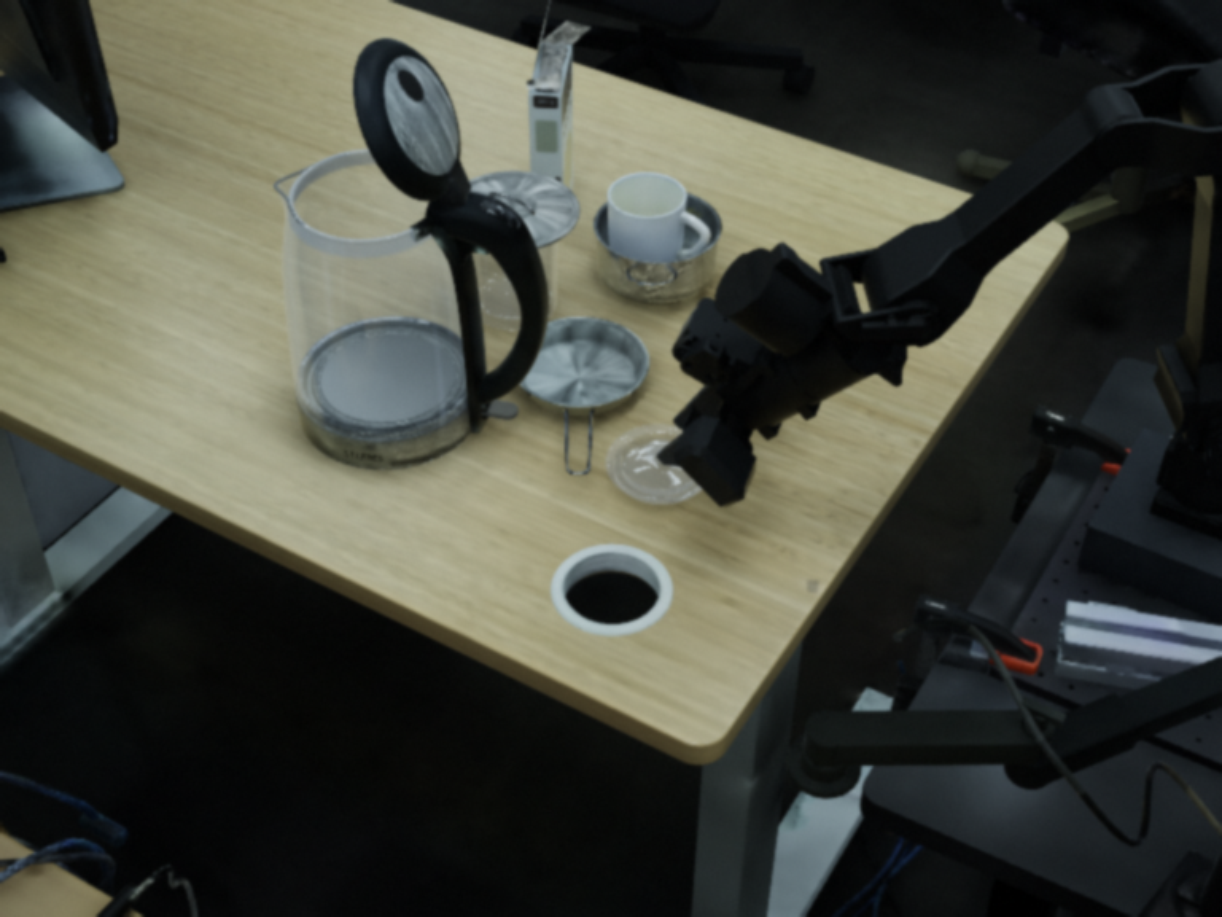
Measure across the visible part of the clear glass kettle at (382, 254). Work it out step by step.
True span ~ 19.9 cm
Edges: (281, 267), (532, 236)
Span in pixels = sqrt((532 - 281)**2 + (267 - 236)**2) = 253 px
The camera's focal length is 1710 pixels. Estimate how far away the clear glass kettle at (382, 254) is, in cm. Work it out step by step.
Depth = focal length * true span / span in pixels = 1710 * 19.9 / 253 = 134.5 cm
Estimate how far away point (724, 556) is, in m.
1.360
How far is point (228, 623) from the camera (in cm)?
235.9
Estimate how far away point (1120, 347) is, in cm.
280.4
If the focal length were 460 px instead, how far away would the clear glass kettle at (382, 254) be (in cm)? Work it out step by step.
Depth = focal length * true span / span in pixels = 460 * 19.9 / 253 = 36.2 cm
